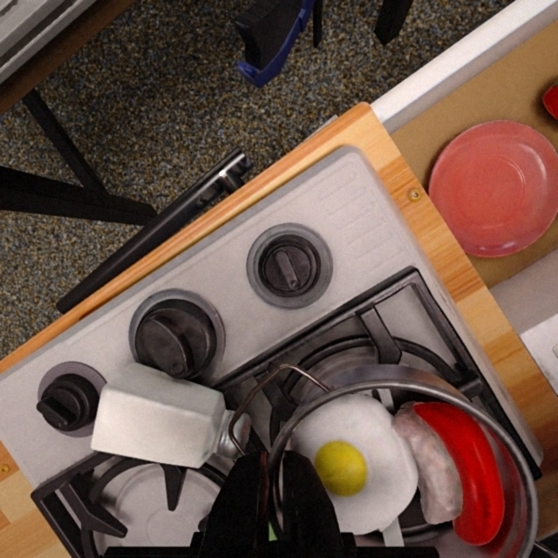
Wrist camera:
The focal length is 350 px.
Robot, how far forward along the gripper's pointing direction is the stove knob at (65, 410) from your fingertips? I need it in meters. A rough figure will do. approximately 0.07 meters
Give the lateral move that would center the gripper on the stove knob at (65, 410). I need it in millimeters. left: 124 millimeters
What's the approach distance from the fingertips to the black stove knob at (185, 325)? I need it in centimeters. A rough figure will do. approximately 6 centimeters
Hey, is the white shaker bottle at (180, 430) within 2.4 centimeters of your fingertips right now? no
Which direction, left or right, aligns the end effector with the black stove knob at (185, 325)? left
